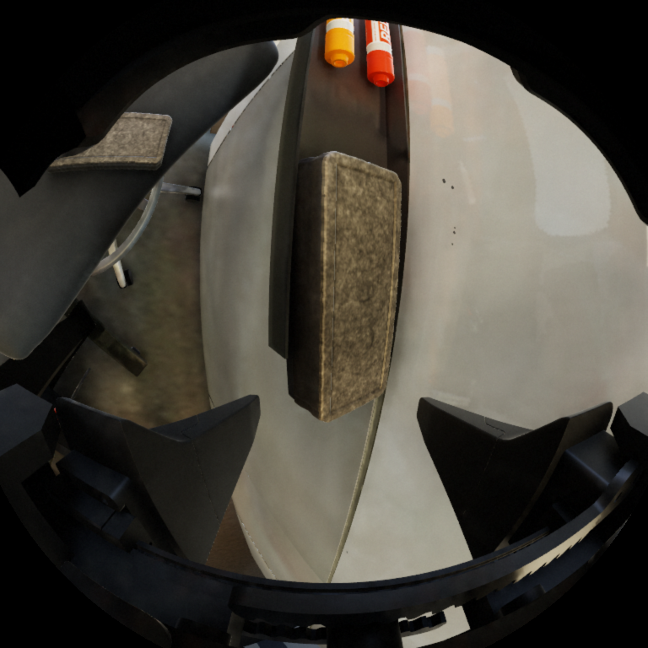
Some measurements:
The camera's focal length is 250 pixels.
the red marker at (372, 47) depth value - 9 centimeters
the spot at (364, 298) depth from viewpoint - 11 centimeters
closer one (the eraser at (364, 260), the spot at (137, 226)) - The eraser at (364, 260)
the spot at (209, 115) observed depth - 19 centimeters
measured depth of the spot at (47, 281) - 13 centimeters
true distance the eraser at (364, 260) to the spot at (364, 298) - 2 centimeters
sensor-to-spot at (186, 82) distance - 14 centimeters
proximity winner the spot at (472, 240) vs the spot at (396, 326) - The spot at (472, 240)
